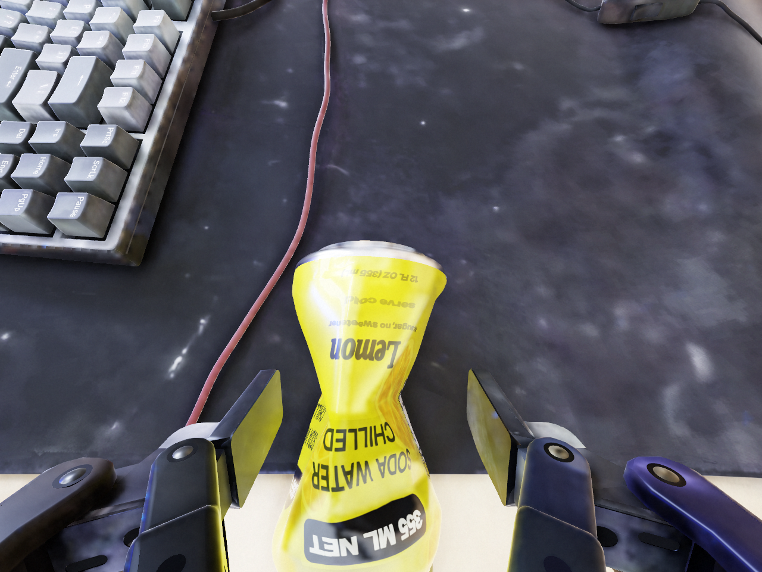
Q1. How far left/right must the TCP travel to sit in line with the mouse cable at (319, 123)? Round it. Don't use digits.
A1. four centimetres left

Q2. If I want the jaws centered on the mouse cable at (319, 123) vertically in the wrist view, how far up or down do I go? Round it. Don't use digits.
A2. twelve centimetres up

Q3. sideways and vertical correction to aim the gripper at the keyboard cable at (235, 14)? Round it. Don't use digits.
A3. ten centimetres left, twenty centimetres up

